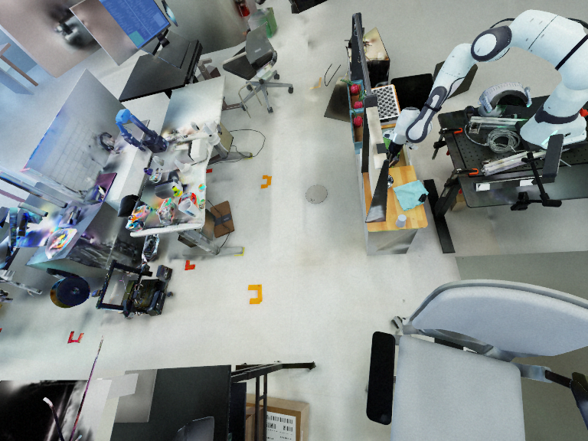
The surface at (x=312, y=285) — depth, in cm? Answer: Around 183 cm
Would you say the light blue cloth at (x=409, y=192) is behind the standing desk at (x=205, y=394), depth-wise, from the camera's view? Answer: Yes
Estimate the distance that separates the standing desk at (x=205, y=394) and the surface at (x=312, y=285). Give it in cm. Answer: Around 111 cm
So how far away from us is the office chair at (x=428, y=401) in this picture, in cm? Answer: Around 100 cm
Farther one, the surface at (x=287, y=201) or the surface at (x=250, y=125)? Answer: The surface at (x=250, y=125)
